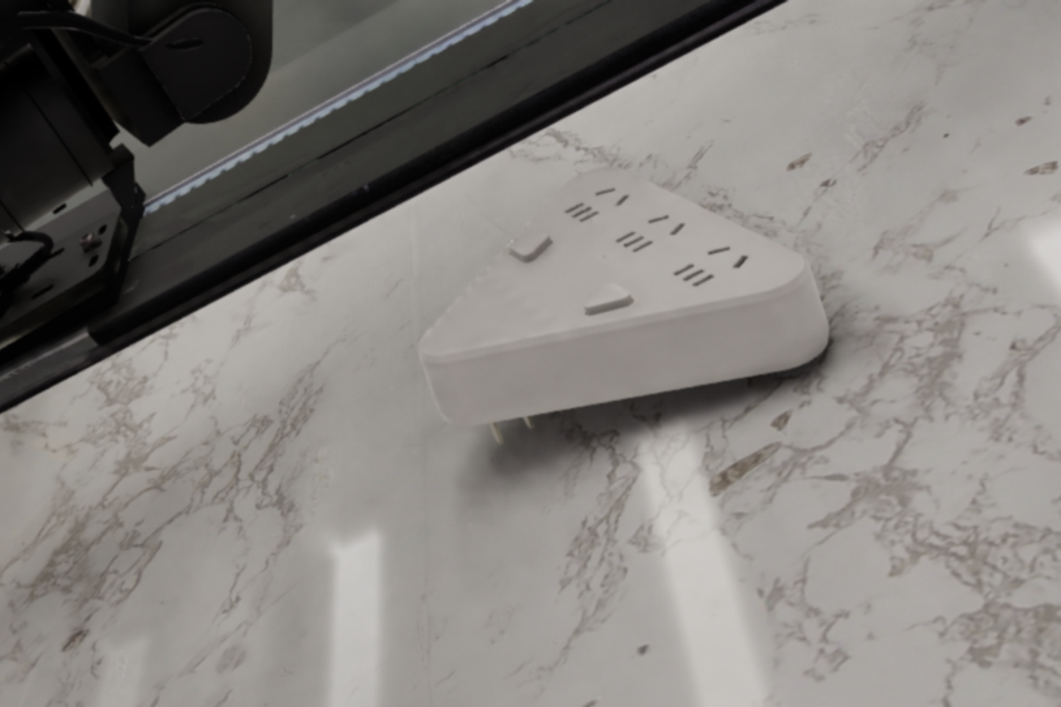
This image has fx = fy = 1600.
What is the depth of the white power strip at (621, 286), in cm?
54.2
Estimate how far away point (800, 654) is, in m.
0.43
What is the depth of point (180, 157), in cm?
100.4
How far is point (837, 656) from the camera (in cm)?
42.5
